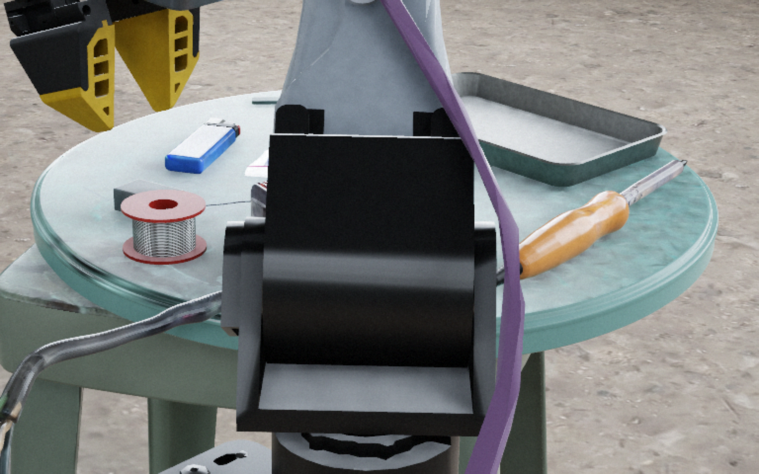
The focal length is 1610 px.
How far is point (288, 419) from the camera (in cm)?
51.0
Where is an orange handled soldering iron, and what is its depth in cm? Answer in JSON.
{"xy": [582, 229], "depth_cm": 87.8}
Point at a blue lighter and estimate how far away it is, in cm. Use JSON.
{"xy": [191, 148], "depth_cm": 101.5}
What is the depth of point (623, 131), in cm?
107.1
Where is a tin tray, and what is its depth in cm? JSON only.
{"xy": [518, 126], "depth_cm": 109.6}
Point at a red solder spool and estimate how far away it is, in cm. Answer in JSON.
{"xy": [152, 238], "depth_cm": 86.9}
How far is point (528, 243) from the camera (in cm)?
85.0
